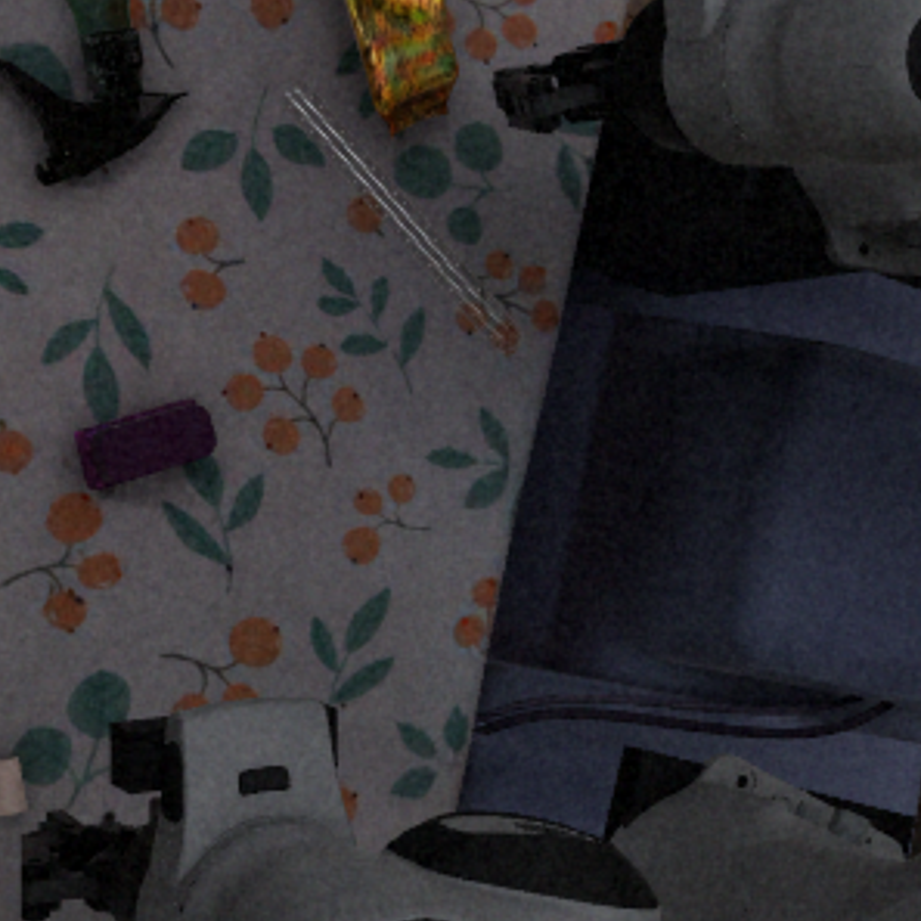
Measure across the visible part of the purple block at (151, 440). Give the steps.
Real span: about 6.9 cm
Opposite edges: (81, 462), (210, 423)
Span in pixels = sqrt((210 - 81)^2 + (462 - 423)^2) = 135 px
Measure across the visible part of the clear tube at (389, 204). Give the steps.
Real span: about 19.6 cm
Opposite edges: (290, 90), (514, 347)
Span in pixels = sqrt((514 - 290)^2 + (347 - 90)^2) = 341 px
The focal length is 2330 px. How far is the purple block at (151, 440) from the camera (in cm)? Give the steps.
Distance from the camera = focal length * real span / span in pixels = 2330 * 6.9 / 135 = 119.1 cm
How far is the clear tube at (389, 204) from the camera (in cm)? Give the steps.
Distance from the camera = focal length * real span / span in pixels = 2330 * 19.6 / 341 = 133.9 cm
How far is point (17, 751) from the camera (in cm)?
120.9
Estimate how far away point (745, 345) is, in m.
1.586
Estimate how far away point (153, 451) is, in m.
1.219
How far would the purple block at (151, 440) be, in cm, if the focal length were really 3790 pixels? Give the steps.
Distance from the camera = focal length * real span / span in pixels = 3790 * 6.9 / 135 = 193.7 cm
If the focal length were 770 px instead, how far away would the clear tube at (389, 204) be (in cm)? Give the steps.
Distance from the camera = focal length * real span / span in pixels = 770 * 19.6 / 341 = 44.3 cm
